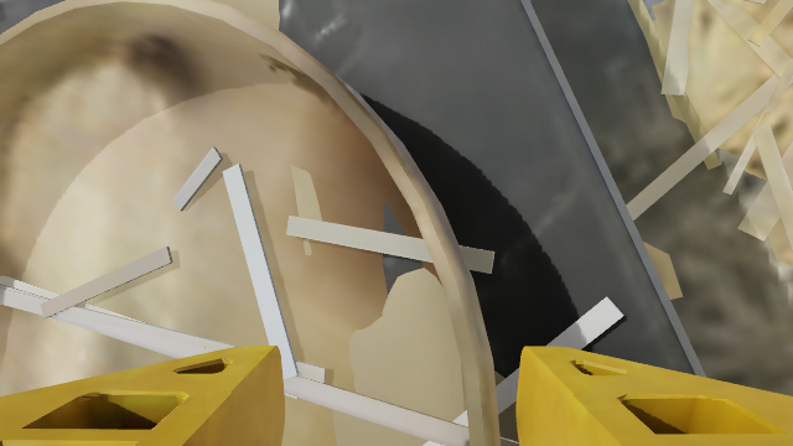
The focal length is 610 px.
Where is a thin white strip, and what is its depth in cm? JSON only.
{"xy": [234, 179], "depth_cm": 13.4}
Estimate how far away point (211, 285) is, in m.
0.139
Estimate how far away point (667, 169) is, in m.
0.164
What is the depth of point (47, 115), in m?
0.155
